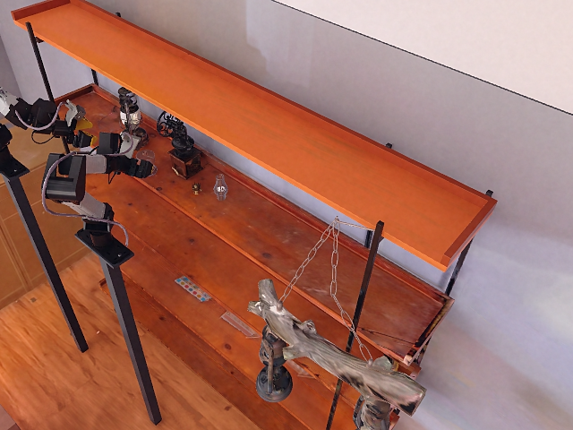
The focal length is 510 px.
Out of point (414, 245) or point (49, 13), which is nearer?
point (414, 245)

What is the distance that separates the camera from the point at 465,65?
116.4 cm

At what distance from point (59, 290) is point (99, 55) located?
1240 millimetres

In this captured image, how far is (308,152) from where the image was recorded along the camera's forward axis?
55.86 inches

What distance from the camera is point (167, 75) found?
5.535 ft

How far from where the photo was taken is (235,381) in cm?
263.7

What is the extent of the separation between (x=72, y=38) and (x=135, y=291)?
1.603 metres

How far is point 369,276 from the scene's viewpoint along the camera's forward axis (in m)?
1.302

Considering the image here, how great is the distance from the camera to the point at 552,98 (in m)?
1.075

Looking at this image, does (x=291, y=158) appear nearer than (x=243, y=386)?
Yes

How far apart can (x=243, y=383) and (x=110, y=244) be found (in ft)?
4.244

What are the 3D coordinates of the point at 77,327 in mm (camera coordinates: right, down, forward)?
(-1106, 594, 2699)

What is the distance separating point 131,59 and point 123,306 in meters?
0.885

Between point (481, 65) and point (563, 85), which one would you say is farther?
point (481, 65)

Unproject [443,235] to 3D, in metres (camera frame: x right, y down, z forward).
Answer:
(0.373, 0.048, 1.210)

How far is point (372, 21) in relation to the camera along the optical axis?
1260mm

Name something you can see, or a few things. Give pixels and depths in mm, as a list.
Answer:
- glass chimney (218, 188): 1806 mm
- black coffee grinder (186, 159): 1884 mm

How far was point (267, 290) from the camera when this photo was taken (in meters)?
1.591
